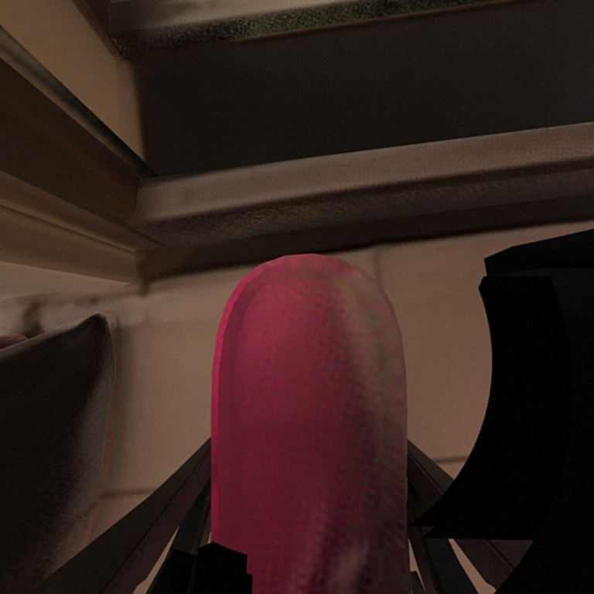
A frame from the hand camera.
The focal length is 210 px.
How far apart are point (x=5, y=36) and point (x=301, y=550) in real space, point to point? Reply in plain English. -> The direct distance between point (x=5, y=36) and point (x=301, y=550) works out to 0.221 metres.
What depth would a depth sensor at the camera report for point (x=5, y=36)? Reply in plain English. -> The z-distance from the camera to point (x=5, y=36) is 0.077 metres.
Checking: how far is point (x=370, y=367) from point (x=282, y=476)? Reply in plain English. -> The distance of point (x=370, y=367) from point (x=282, y=476) is about 0.055 metres.
Straight-line distance, point (x=199, y=465) to point (x=346, y=418)? Reply in plain English. -> distance from point (x=199, y=465) to point (x=346, y=418) is roughly 0.057 metres
How far into the scene is point (x=301, y=550), counting from the camera? Reply in plain English. -> Point (x=301, y=550) lies at roughly 0.082 metres from the camera.
What is the distance between the camera and point (x=399, y=461)? Reply in plain English. -> The range from the camera to point (x=399, y=461) is 0.081 metres.
Point (x=346, y=418) — depth? Reply in plain English. -> The camera sees point (x=346, y=418) at a depth of 0.086 metres.
How far is point (x=199, y=465) from me, looking through this camera? Reply in plain English. -> The camera is separated from point (x=199, y=465) by 0.075 metres.
